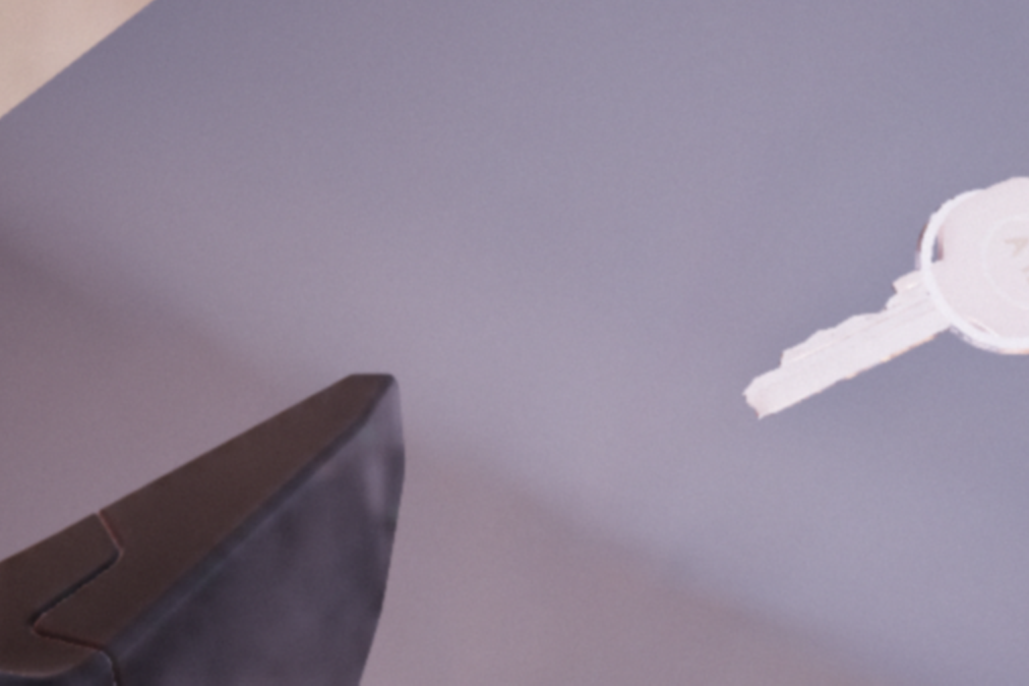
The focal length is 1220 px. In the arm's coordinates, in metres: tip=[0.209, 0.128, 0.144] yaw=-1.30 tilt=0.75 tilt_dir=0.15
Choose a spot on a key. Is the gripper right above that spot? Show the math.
Key: at (987, 296)
Spot straight below the gripper: (644, 528)
Error right in the picture: about 0.051 m
Error up in the picture: about 0.035 m
Picture right, in the arm's axes = (cos(yaw), sin(yaw)) = (cos(-1.30), sin(-1.30)) = (0.267, -0.964)
Picture up, in the arm's axes = (-sin(yaw), cos(yaw)) = (0.964, 0.267)
Move = error right * picture right + error up * picture up = 0.051 * (0.267, -0.964) + 0.035 * (0.964, 0.267) = (0.047, -0.040) m
Goal = tip + move = (0.209, 0.128) + (0.047, -0.040) = (0.256, 0.088) m
Distance to move = sqrt(0.047^2 + (-0.040)^2) = 0.062 m
Lined up (within 0.02 m)? 0.062 >= 0.02, so no
